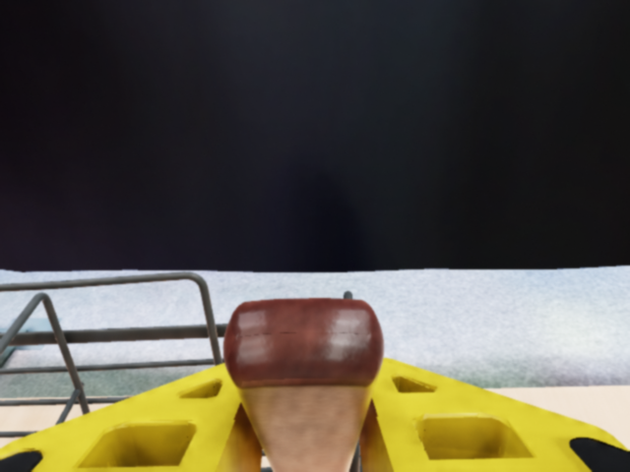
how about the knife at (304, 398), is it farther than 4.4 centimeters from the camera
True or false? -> True
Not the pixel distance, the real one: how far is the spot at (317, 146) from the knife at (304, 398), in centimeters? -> 107.7 centimeters
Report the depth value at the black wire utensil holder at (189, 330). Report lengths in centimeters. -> 20.8 centimeters
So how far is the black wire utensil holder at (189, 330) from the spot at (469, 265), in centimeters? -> 109.0 centimeters
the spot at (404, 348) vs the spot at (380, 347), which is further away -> The spot at (404, 348)
